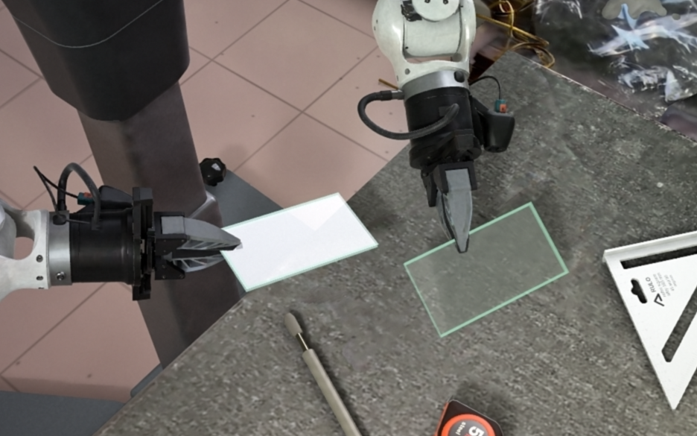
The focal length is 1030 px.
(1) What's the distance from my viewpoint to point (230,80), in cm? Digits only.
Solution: 248.9
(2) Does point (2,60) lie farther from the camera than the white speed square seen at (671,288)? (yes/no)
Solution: Yes
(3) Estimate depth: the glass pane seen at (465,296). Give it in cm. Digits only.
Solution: 107.7
